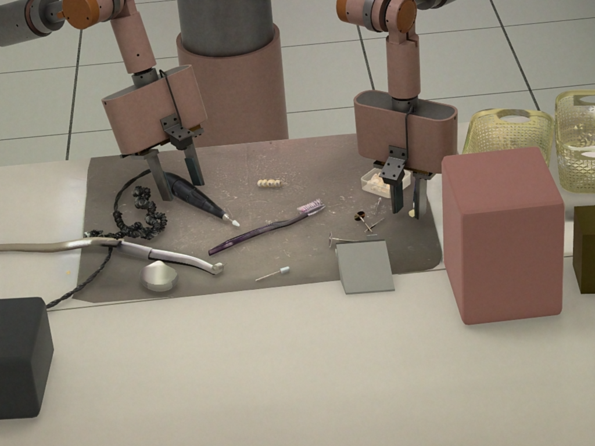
Depth estimate for the purple toothbrush at (x=309, y=209), please. Answer in cm. A rough figure will do.
Answer: It's roughly 225 centimetres from the lens.
What distance separates the silver rotary handpiece at (x=131, y=251) from the spot at (x=474, y=118) (cm)? A rough figure will do.
Answer: Best guess: 53 centimetres.
Please report the distance between the lens and the black rotary handpiece at (x=189, y=191). Answer in cm. A rough figure will do.
Answer: Approximately 228 centimetres.
Please tell me the depth of the spot at (x=138, y=247) as seen from the camera. Answer in cm. A rough figure will do.
Answer: 217 centimetres, roughly.
